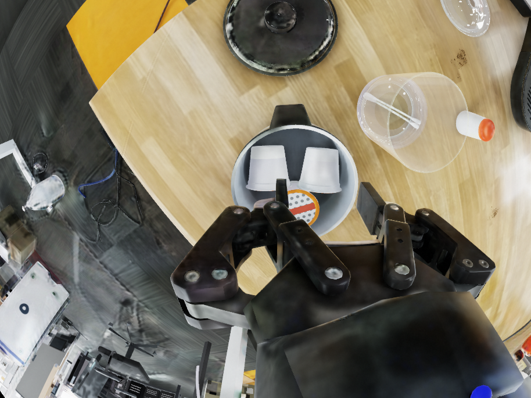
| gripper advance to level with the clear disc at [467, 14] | 9.9 centimeters |
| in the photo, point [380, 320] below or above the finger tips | Below |
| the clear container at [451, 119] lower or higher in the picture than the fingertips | Higher |
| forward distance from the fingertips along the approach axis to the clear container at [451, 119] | 4.3 centimeters |
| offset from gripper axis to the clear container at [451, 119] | 13.9 centimeters right, then 5.7 centimeters up |
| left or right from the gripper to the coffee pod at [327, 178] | Right |
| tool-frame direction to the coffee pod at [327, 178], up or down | Down |
